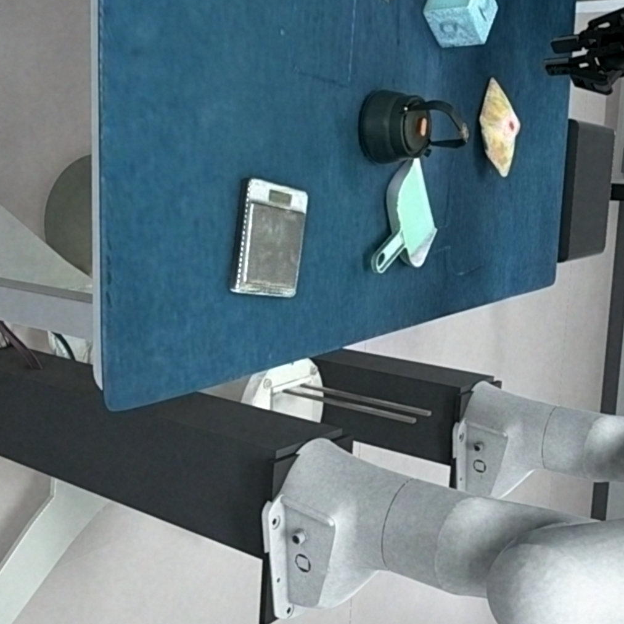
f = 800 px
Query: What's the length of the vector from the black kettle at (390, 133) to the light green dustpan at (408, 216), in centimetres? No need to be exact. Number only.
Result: 18
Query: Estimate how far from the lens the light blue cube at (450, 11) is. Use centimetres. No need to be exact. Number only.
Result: 108
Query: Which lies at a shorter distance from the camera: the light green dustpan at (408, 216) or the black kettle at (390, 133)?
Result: black kettle
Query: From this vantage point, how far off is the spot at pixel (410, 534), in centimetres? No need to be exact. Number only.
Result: 88
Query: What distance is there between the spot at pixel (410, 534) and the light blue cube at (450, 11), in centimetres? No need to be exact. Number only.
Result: 68
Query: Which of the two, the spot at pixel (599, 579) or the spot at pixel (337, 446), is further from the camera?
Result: spot at pixel (337, 446)
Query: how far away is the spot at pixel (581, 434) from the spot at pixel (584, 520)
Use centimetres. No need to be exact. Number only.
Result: 43
